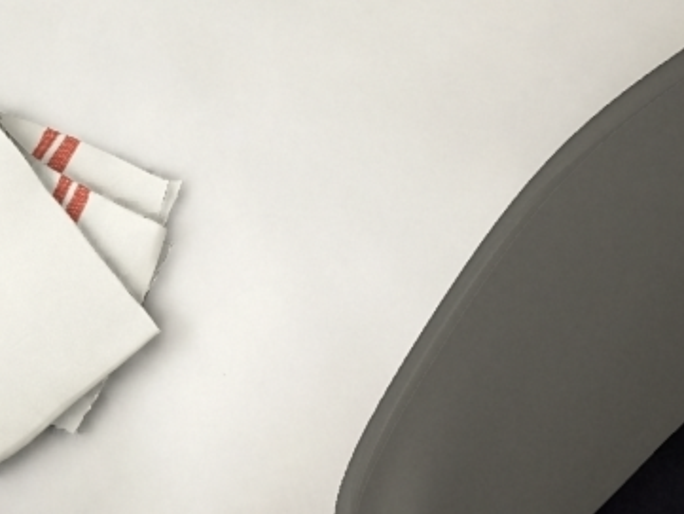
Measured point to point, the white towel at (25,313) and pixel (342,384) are 0.20 m apart.
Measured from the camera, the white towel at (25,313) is 1.66 m away.
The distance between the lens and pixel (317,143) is 1.71 m.
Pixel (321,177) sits 1.71 m from the camera.
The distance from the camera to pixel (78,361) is 1.65 m.
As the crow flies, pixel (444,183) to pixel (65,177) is 0.24 m.
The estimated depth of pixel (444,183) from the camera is 1.71 m.
